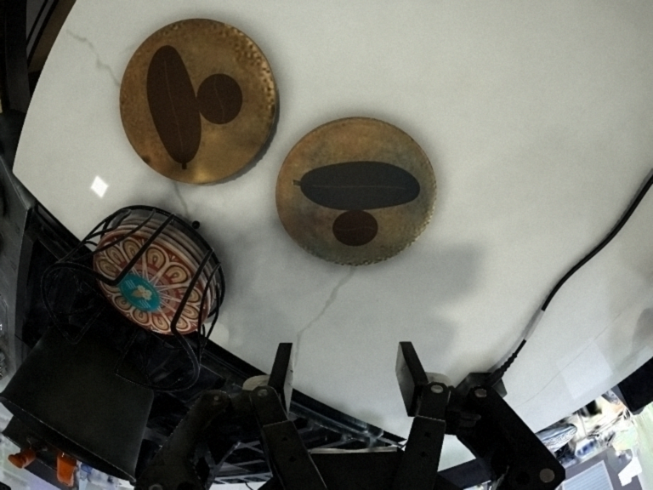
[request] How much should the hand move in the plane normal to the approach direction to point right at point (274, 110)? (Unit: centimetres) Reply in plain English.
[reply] The alignment correction needed for point (274, 110) in the gripper's own frame is 3.9 cm to the left and 13.1 cm up.
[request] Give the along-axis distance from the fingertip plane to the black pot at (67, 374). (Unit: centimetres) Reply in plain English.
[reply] 1.0 cm in the pointing direction.
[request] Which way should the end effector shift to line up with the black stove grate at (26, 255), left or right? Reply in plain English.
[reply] For the black stove grate at (26, 255), it's left.
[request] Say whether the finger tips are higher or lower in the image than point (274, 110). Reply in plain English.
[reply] The finger tips are lower in the image.
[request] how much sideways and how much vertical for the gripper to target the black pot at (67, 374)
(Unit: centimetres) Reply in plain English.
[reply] About 23.9 cm to the left and 5.9 cm down.
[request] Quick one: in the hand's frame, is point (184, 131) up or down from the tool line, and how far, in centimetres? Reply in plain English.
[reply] The up/down move of the end effector in its own frame that lines it up with point (184, 131) is 12.3 cm up.
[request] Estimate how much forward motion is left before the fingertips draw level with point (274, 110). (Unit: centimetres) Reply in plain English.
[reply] About 2.7 cm, forward only.
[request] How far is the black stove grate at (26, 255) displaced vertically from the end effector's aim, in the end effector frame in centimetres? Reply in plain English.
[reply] Looks like 4.1 cm up.
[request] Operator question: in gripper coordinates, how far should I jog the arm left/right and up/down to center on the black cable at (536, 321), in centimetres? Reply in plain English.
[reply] In the end effector's frame, pointing the fingers straight at the black cable at (536, 321) calls for a shift of 19.5 cm to the right and 3.6 cm down.
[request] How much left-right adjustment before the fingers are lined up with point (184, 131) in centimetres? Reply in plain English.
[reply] Estimate: 9.3 cm to the left.
